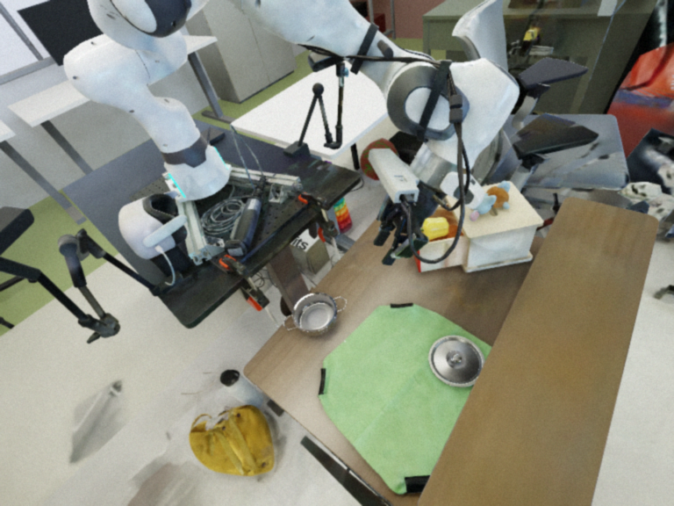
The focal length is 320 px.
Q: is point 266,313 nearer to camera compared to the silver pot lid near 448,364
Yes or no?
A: no
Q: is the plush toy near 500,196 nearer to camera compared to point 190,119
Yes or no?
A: yes
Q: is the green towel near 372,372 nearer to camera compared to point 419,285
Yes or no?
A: yes
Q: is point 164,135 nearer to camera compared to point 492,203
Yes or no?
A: no
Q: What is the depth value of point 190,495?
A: approx. 115.5 centimetres
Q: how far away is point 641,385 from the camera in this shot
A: approx. 111.3 centimetres
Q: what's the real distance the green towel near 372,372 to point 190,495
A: approx. 102.9 centimetres
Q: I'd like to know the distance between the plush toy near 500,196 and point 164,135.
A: approx. 77.7 centimetres
